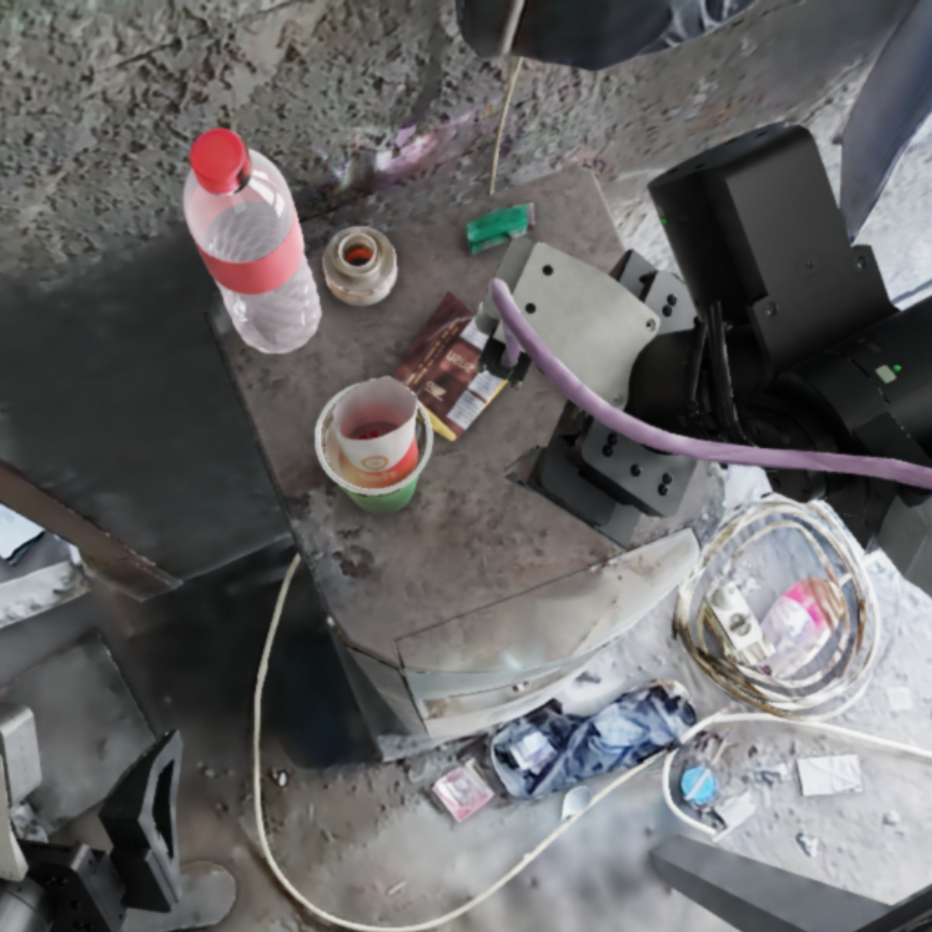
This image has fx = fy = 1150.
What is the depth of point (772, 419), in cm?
40.4
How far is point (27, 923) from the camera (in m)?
0.516
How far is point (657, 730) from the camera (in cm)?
184.8
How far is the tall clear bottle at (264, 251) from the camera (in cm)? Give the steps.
Actual size ≈ 6.3 cm
Opposite edges: (208, 271), (303, 239)
Apparent size = sqrt((303 - 208)^2 + (271 - 239)^2) = 100 px
Depth = focal length * actual size / apparent size = 1150 * 6.3 / 100 = 72.5 cm
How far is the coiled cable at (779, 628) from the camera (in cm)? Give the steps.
Actual size ≈ 33.0 cm
Opposite edges: (732, 699), (844, 532)
Apparent size = sqrt((844 - 732)^2 + (699 - 532)^2) = 201 px
Depth = focal length * actual size / apparent size = 1150 * 33.0 / 201 = 188.8 cm
